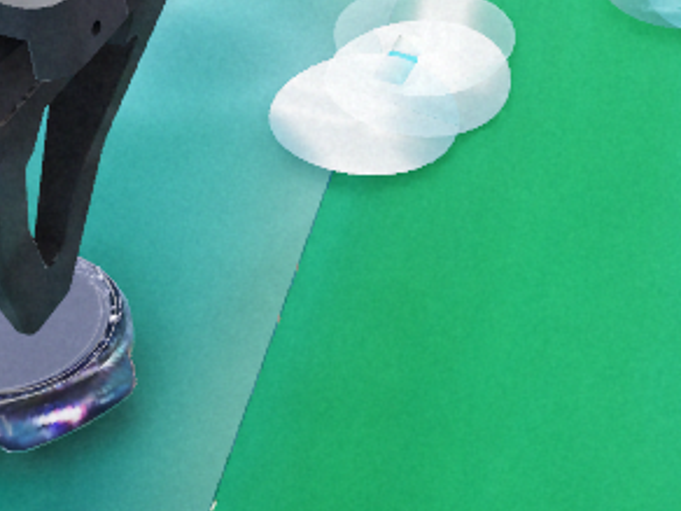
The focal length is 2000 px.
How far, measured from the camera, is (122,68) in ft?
1.163

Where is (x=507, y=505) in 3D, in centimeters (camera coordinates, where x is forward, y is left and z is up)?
(37.8, -3.2, -4.7)

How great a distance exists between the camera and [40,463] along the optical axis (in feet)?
1.283

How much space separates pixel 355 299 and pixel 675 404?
0.235ft

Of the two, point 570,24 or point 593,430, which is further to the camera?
point 570,24

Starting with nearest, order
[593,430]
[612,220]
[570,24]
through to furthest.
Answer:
[593,430] < [612,220] < [570,24]

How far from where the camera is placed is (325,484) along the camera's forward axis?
38.5 centimetres

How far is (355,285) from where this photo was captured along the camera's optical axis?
0.425 meters

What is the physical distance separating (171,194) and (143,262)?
0.022 m

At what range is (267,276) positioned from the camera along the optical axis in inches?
16.78

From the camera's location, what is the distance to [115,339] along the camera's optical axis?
398 millimetres

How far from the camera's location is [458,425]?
15.50 inches

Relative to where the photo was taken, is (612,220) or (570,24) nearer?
(612,220)

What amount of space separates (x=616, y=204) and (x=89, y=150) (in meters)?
0.131

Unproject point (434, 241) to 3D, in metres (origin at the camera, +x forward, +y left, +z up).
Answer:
(0.434, -0.021, 0.003)

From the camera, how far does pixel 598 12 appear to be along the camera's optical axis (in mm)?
492

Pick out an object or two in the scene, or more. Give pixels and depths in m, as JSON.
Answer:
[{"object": "clear plastic disc", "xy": [404, 3], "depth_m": 0.495}, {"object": "translucent disc", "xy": [411, 87], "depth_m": 0.469}]
